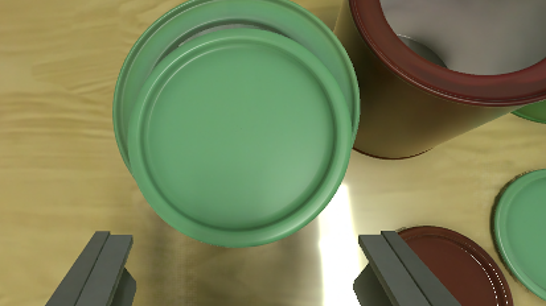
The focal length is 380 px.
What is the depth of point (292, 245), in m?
0.266
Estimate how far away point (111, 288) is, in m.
0.099
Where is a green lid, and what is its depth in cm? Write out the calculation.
Pixel: (282, 151)
Edges: (160, 217), (318, 59)
Apparent span = √((318 − 160)² + (217 − 59)²) = 223 px
Real span ≈ 8.7 cm
Distance = focal length × real span ÷ apparent span = 380 × 8.7 ÷ 223 = 14.8 cm
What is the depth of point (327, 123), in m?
0.146
